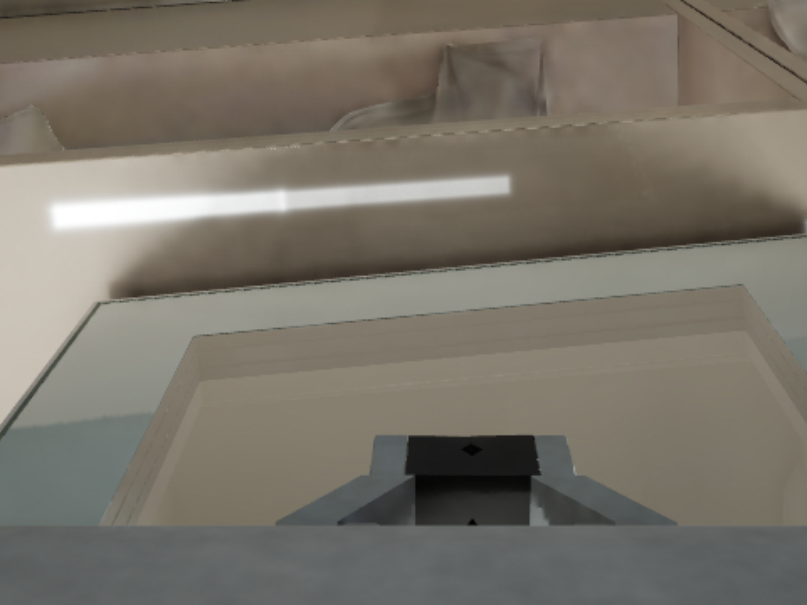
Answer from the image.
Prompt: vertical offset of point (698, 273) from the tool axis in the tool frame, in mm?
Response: Down: 80 millimetres

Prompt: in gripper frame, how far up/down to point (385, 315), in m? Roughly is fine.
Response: Down: 0.09 metres

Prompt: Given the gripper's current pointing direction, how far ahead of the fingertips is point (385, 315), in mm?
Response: 371 millimetres

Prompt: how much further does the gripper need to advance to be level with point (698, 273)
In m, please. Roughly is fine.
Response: 0.39 metres

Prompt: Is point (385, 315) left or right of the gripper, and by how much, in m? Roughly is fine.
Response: Left: 0.03 metres

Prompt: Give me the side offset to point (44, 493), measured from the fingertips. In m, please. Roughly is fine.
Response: Left: 0.14 metres

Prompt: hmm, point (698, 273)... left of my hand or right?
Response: Right

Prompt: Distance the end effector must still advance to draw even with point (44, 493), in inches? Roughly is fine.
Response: 9 inches

